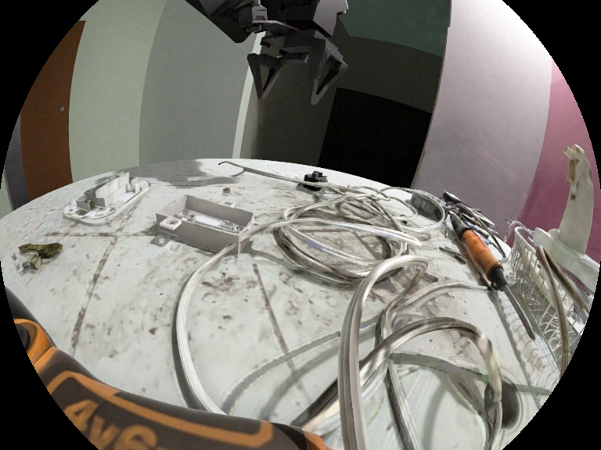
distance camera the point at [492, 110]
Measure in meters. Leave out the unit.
0.633
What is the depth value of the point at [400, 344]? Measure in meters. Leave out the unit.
0.079
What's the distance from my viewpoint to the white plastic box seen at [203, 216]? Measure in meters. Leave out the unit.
0.172
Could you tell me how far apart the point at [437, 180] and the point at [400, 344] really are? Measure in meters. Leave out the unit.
1.122
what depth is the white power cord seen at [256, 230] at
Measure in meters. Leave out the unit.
0.142
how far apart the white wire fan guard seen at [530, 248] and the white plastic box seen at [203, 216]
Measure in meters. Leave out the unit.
0.348
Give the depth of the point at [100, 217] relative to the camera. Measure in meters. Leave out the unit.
0.125
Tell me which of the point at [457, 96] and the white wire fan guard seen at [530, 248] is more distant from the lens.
point at [457, 96]
